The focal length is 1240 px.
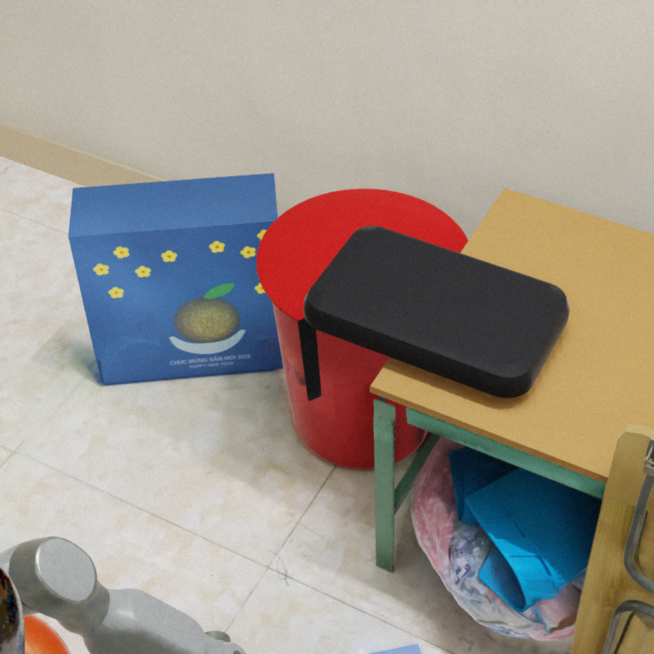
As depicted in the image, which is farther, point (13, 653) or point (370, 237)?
point (370, 237)

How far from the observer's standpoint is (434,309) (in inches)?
77.08

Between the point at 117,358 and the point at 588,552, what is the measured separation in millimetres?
1081

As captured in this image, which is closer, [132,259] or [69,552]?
[69,552]

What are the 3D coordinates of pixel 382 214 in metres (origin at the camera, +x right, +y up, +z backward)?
(0.105, 0.211, -2.317)

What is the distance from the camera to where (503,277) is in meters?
2.007

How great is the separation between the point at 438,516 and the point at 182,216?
76.0 cm

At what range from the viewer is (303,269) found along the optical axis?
2.217 meters

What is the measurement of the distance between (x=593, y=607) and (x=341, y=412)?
24.16 inches

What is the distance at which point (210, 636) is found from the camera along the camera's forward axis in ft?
6.022

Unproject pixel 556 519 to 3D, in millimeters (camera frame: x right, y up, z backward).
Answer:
(377, -317, -2032)

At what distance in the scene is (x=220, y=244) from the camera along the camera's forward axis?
2.402m

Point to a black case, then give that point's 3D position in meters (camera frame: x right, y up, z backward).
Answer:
[411, 292], at (0.136, 0.055, -1.986)

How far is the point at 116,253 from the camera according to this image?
2.391 meters

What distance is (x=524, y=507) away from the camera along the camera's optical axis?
6.727 ft

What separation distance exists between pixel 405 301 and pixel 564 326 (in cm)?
25.8

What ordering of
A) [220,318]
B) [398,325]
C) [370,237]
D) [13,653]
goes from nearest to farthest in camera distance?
[13,653] → [398,325] → [370,237] → [220,318]

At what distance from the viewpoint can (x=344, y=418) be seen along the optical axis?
2356 millimetres
